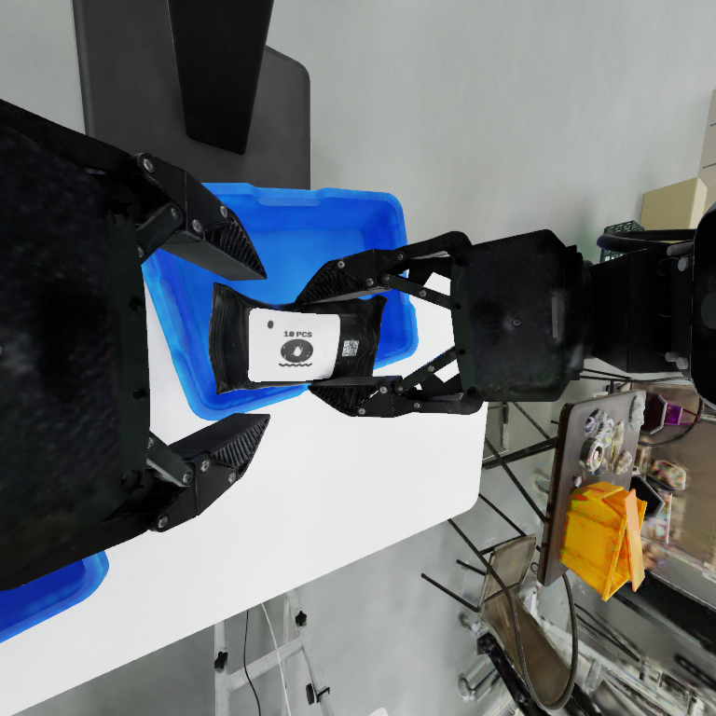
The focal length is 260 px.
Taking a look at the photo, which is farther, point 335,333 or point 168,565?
point 168,565

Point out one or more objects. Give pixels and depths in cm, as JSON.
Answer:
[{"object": "table", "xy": [314, 666], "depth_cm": 84.2}, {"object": "pale orange slab", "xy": [631, 522], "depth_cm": 88.8}, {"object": "black packet", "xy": [317, 335], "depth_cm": 18.8}, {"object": "orange bin", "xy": [591, 514], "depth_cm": 94.9}]

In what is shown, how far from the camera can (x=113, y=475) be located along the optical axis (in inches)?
2.46

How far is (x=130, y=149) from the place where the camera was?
65.3 centimetres

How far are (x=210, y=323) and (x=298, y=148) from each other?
95.1cm

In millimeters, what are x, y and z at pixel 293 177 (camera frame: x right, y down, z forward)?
(-212, -590, 846)

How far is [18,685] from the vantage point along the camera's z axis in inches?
11.44

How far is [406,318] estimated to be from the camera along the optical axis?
0.41 m

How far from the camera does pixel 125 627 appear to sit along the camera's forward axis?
1.094 feet

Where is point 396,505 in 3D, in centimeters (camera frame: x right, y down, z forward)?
(8.1, 30.9, 54.1)

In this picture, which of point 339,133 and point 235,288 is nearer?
point 235,288

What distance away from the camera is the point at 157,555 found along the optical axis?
341mm

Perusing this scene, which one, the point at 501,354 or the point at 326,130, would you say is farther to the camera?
the point at 326,130

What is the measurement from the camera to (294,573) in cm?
44.3

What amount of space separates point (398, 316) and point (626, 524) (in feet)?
3.71

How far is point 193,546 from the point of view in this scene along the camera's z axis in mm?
361

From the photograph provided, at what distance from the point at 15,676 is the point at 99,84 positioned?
1080mm

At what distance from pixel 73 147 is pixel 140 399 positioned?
70 millimetres
